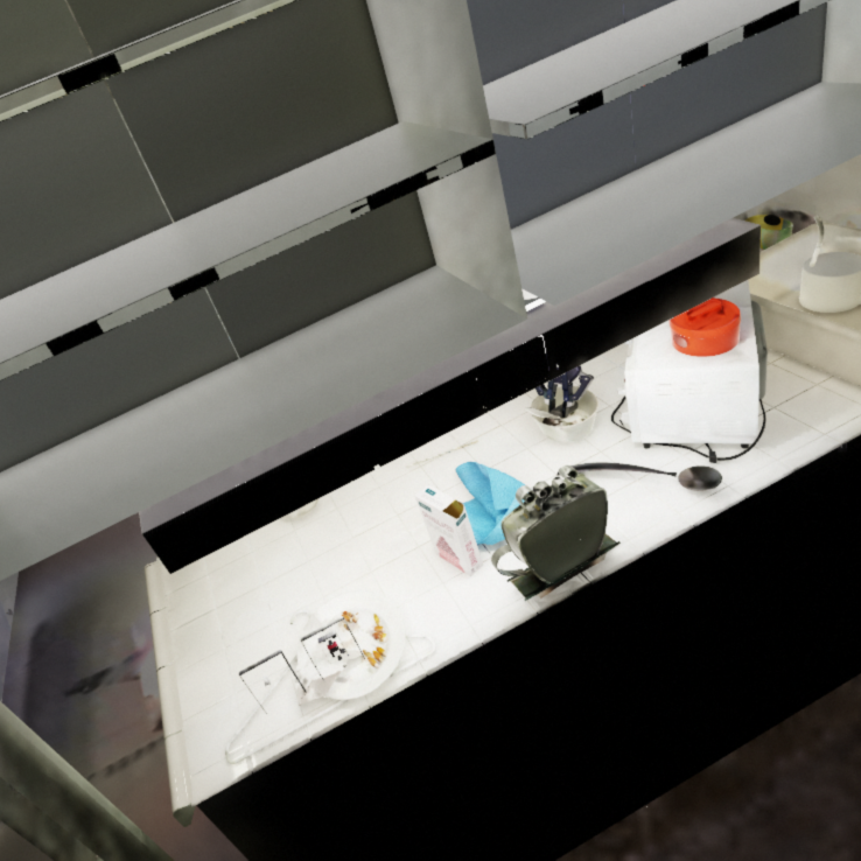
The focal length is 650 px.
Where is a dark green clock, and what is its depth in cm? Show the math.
Location: (547, 536)
Edges: (493, 565), (607, 495)
Span in pixels = sqrt((607 - 493)**2 + (565 - 495)**2) = 134 px
True span ~ 22.6 cm
Depth = focal length * true span / span in pixels = 650 * 22.6 / 134 = 109.6 cm
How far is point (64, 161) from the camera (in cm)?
86.6
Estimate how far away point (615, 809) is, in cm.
161.5
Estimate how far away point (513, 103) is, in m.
0.85
